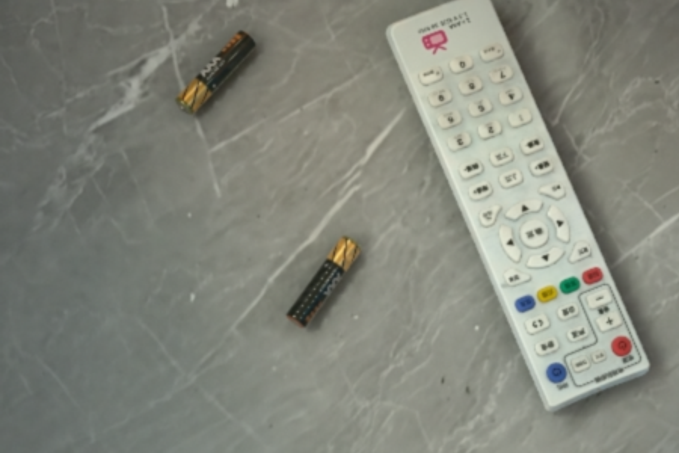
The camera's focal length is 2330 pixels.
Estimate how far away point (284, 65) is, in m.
1.029
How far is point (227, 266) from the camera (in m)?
1.003
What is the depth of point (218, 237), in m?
1.006
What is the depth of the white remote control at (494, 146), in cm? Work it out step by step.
Actual size ≈ 18.2 cm
Edge pixels: (435, 7), (599, 391)
Size in the image = sqrt((599 - 435)^2 + (391 - 7)^2) = 418 px
Depth = focal length * actual size / size in the image = 2330 * 18.2 / 418 = 101.4 cm
